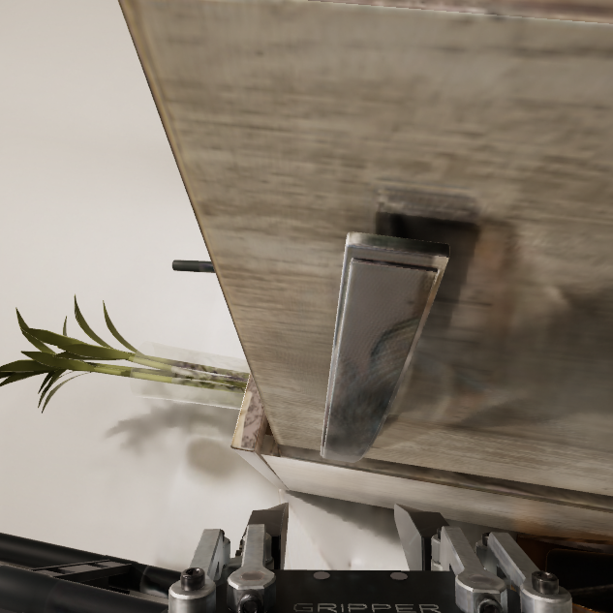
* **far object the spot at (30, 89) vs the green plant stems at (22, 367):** The spot at (30, 89)
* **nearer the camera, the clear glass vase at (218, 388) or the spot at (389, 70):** The spot at (389, 70)
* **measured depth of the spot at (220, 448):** 75.7 cm
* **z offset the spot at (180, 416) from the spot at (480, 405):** 56.4 cm
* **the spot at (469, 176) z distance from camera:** 9.6 cm
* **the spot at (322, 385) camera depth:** 22.5 cm
